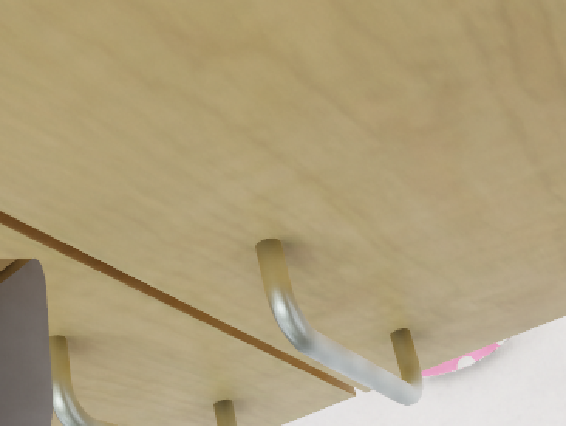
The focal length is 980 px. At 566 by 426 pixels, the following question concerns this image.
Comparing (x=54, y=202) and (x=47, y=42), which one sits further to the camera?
(x=54, y=202)

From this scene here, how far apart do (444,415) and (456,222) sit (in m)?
0.473

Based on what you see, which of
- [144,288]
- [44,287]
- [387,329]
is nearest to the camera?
[44,287]

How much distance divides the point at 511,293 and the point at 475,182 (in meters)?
0.091

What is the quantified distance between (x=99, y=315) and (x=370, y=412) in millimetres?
501

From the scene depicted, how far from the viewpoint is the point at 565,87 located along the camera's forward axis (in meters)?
0.248

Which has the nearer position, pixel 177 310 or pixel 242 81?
pixel 242 81

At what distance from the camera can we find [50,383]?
0.369 ft

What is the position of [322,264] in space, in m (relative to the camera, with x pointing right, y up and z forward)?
(0.012, -0.016, 0.306)

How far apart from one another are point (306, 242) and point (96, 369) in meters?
0.098

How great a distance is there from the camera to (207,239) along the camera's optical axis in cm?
27.8

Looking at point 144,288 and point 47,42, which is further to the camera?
point 144,288

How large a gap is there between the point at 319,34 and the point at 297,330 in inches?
3.80

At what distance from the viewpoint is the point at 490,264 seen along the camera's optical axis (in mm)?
332

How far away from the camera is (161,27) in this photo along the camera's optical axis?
200mm

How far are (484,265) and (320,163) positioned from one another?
0.332 ft

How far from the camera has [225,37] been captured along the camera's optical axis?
20.7cm

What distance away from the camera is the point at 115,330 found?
317 mm

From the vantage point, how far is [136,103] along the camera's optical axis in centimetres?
21.9

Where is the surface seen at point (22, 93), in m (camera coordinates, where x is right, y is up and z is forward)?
(-0.055, 0.025, 0.209)

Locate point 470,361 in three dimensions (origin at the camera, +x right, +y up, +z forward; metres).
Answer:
(0.142, -0.112, 0.732)

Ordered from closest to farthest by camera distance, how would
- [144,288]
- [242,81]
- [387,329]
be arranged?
[242,81]
[144,288]
[387,329]

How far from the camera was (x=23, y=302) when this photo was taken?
0.103 metres
